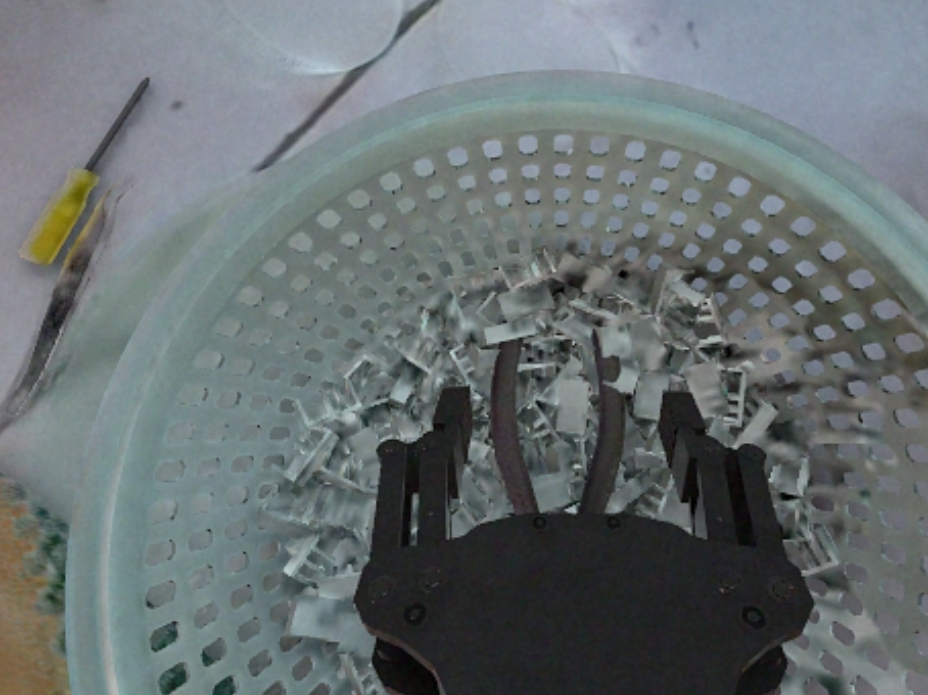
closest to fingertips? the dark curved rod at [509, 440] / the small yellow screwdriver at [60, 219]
the dark curved rod

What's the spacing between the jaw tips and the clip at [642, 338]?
about 4.8 cm

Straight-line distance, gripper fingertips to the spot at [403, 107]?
about 10.4 cm

